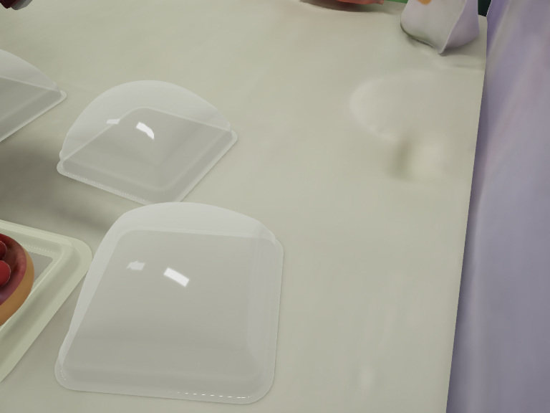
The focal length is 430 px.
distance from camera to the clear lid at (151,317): 125 mm
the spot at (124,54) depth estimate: 315 mm
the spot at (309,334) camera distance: 153 mm
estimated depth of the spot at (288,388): 139 mm
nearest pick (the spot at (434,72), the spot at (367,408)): The spot at (367,408)
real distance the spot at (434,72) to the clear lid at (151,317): 266 mm
